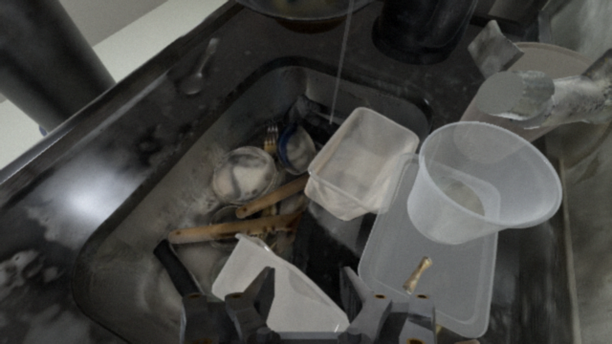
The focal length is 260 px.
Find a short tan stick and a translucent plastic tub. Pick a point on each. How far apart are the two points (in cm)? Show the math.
Short tan stick: at (408, 284), depth ≈ 24.7 cm
Translucent plastic tub: at (494, 166), depth ≈ 26.7 cm
Gap across the image ≈ 14.9 cm
Depth gap = 26.7 − 24.7 = 2.0 cm
Total distance = √(gap across the image² + depth gap²) = √(14.9² + 2.0²) = 15.0 cm
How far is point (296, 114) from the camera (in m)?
0.517
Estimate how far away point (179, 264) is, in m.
0.353
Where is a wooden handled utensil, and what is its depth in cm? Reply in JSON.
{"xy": [185, 238], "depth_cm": 36.3}
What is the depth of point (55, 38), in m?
0.397
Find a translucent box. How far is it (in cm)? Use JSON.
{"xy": [372, 148], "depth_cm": 45.3}
